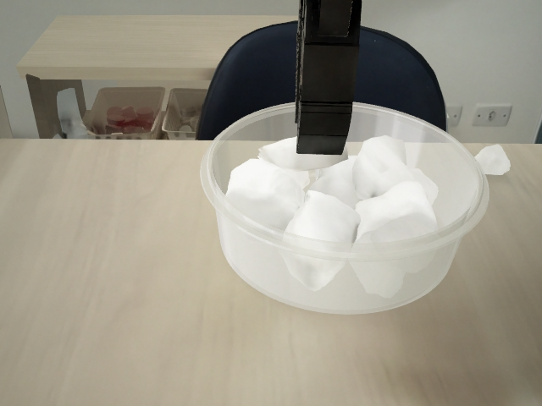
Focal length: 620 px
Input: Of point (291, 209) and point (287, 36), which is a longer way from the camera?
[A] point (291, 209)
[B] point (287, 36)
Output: [B]
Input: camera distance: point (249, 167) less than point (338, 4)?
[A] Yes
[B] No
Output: [B]
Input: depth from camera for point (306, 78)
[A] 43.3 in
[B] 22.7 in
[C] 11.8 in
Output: [C]
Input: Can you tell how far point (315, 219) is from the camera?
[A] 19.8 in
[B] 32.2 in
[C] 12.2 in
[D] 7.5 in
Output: [C]
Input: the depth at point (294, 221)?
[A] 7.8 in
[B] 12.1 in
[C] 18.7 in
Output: [B]
